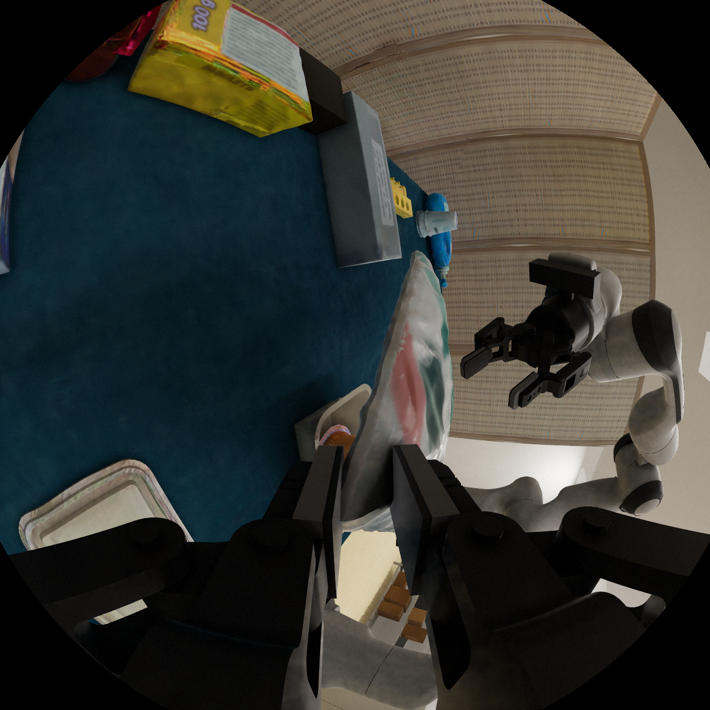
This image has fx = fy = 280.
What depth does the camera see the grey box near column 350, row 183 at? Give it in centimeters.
approx. 29.5 centimeters
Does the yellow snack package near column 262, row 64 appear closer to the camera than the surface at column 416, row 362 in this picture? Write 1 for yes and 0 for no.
0
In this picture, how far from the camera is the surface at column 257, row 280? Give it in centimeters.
approx. 23.7 centimeters
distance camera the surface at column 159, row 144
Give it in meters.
approx. 0.126 meters
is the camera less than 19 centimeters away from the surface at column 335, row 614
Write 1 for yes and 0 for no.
0
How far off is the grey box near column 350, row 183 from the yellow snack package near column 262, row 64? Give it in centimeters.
approx. 18.7 centimeters
